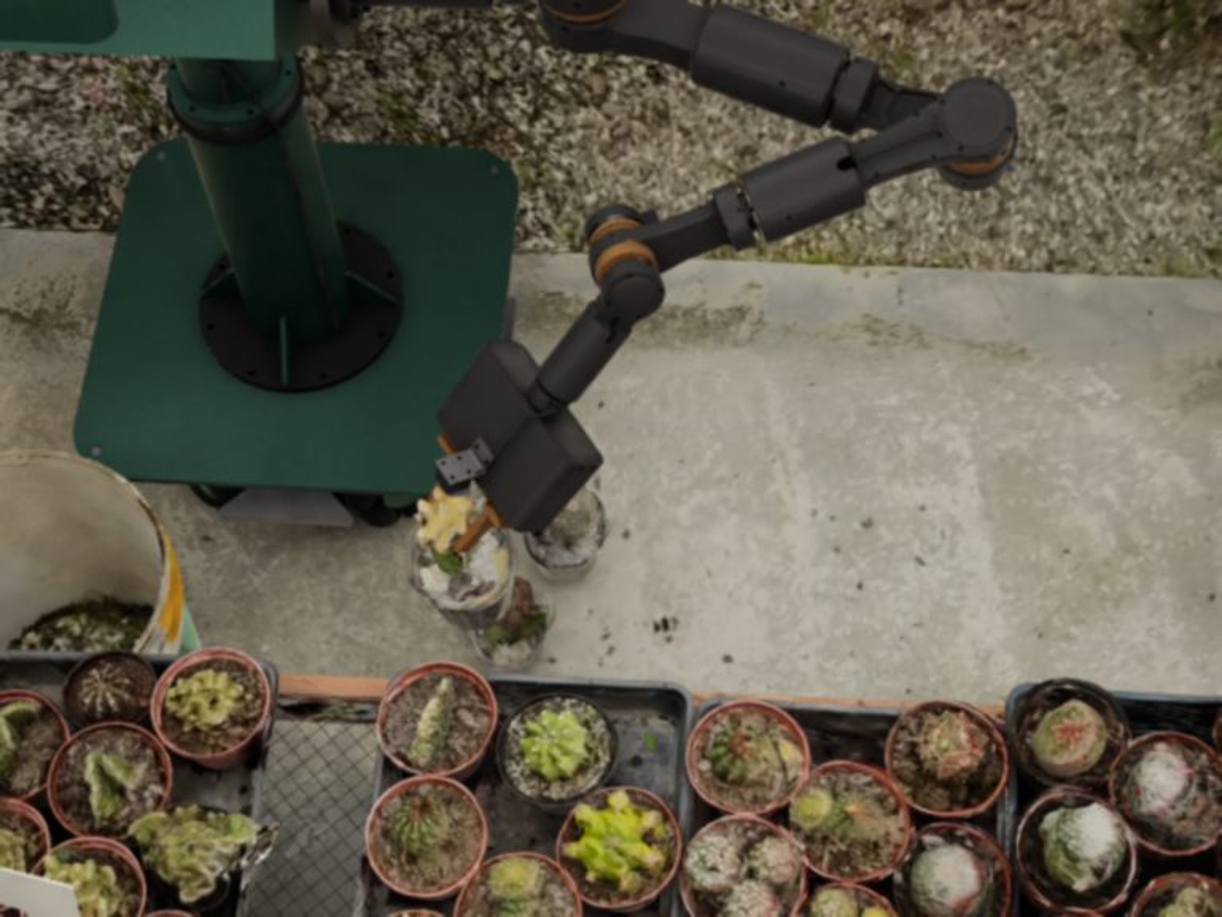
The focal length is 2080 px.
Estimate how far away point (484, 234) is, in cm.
259.6
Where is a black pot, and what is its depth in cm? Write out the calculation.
Location: (578, 758)
Edge pixels: (528, 802), (585, 697)
Apparent span = sqrt((585 - 528)^2 + (802 - 697)^2) = 119 px
Real span: about 10.0 cm
Distance = focal length * real span / apparent span = 2080 * 10.0 / 119 = 174.8 cm
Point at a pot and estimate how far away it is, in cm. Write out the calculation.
Location: (417, 812)
Edge pixels: (397, 892), (454, 780)
Apparent span = sqrt((454 - 397)^2 + (892 - 780)^2) = 126 px
Real span: about 10.2 cm
Distance = focal length * real span / apparent span = 2080 * 10.2 / 126 = 168.4 cm
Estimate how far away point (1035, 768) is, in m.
1.703
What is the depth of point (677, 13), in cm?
176.3
